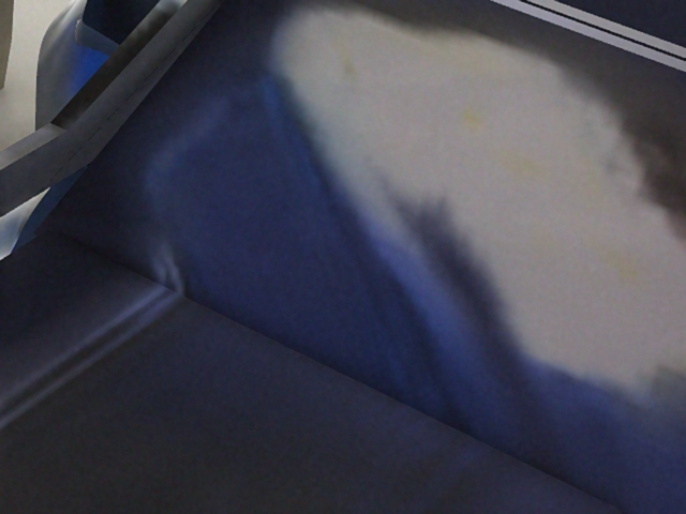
Give the 3D distance separating the point at <556, 463> and the point at <612, 330>.
Answer: 32 millimeters.
How far back from the lens is the point at <612, 330>?
[A] 1281 millimeters
[B] 762 millimeters
[C] 453 millimeters
[D] 269 millimeters
Answer: D
How far is the point at <381, 301> to the point at <495, 362>?
[A] 24 millimeters
[B] 13 millimeters
Answer: A
Let me know the depth of the point at <143, 498>.
[A] 276 millimeters
[B] 147 millimeters
Answer: A
If you stretched a string from the point at <416, 111> straight to the point at <143, 498>, how long would it be?
[A] 672 millimeters
[B] 161 millimeters
[C] 328 millimeters
[D] 78 millimeters
Answer: D
Give me the depth of the point at <416, 111>.
[A] 271 millimeters
[B] 163 millimeters
Answer: A
